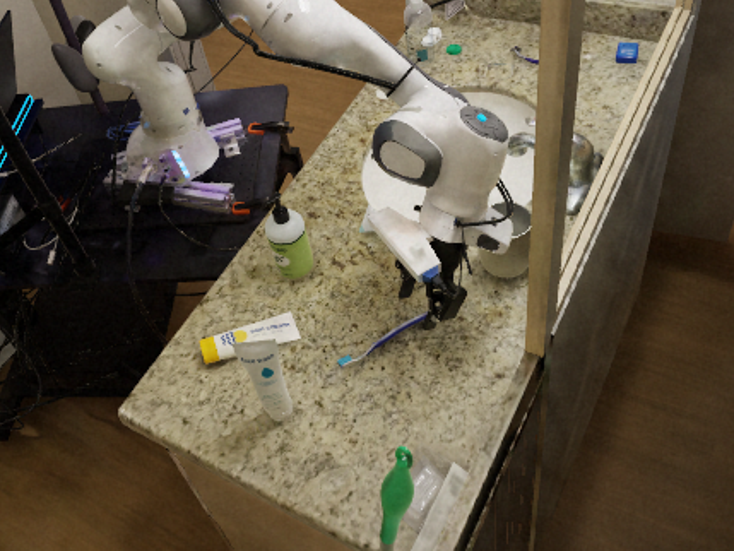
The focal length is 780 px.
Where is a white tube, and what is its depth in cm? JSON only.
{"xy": [272, 331], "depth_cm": 128.6}
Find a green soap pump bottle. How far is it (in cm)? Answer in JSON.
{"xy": [291, 254], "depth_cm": 131.2}
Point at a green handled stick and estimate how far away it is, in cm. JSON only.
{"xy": [394, 498], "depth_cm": 77.2}
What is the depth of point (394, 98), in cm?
117.8
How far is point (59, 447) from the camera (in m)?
2.206
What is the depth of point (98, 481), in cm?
210.7
